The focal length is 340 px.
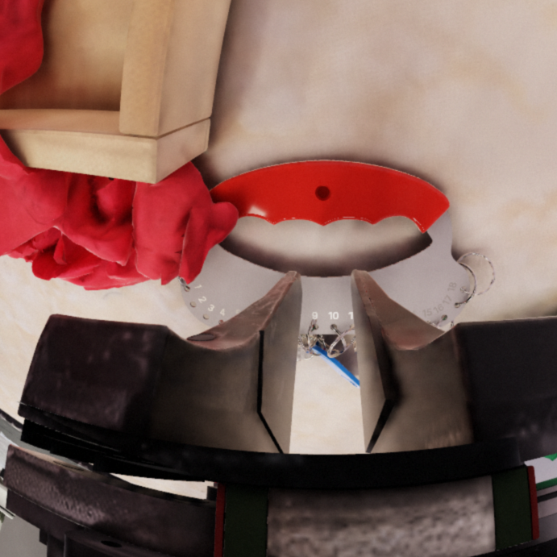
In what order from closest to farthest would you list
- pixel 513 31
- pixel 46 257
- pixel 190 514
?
pixel 190 514
pixel 513 31
pixel 46 257

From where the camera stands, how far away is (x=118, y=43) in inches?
4.75

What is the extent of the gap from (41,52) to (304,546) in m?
0.204

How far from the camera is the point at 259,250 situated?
0.179 m

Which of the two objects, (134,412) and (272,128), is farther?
(272,128)

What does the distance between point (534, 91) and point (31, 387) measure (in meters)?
0.196

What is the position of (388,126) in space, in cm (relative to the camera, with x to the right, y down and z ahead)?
(4.7, -6.7, 13.6)

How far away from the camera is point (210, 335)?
79mm

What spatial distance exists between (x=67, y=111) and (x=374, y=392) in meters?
0.176

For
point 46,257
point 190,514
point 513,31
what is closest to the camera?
point 190,514

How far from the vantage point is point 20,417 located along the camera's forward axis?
37.8cm

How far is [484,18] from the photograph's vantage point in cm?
10.0

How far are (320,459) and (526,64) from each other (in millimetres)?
175

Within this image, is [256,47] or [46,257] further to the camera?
[46,257]

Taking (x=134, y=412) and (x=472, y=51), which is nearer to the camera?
(x=134, y=412)

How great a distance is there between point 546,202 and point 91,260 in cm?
25.4

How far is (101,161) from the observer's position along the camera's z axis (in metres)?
0.105

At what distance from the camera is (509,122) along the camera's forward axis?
0.123m

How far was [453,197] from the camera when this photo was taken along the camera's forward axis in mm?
148

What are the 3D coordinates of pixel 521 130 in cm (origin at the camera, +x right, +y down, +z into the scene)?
(11.4, -7.0, 12.4)

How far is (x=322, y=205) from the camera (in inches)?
5.92

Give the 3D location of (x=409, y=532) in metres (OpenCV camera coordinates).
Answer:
(0.010, 0.022, 0.023)
